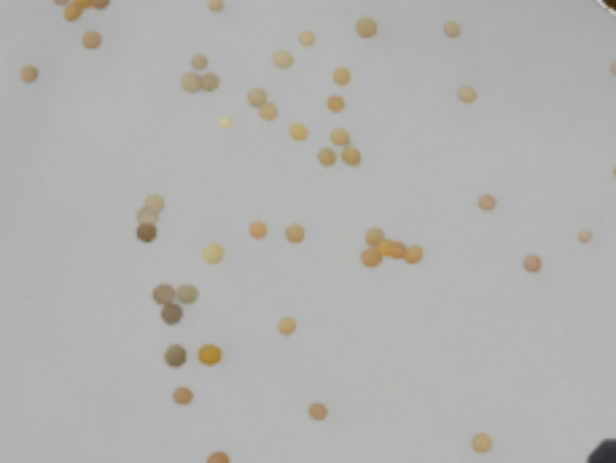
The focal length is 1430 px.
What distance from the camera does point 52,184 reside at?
13.77 inches

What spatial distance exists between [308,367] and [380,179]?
0.159ft

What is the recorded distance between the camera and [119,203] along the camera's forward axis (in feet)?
1.138

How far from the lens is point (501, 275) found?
333 mm

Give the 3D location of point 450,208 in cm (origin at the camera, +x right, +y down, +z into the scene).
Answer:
(3.4, -0.6, 33.9)

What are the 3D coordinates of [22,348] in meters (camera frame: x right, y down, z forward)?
(-0.065, 0.027, 0.339)

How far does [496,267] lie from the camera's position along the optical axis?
1.095ft

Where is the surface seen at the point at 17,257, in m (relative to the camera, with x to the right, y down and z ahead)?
(-0.067, 0.006, 0.345)

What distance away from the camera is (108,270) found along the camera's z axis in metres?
0.342

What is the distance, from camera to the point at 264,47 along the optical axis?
1.165ft

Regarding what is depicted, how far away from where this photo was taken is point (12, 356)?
33.9cm

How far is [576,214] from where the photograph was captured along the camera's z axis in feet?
1.101

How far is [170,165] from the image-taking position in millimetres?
349
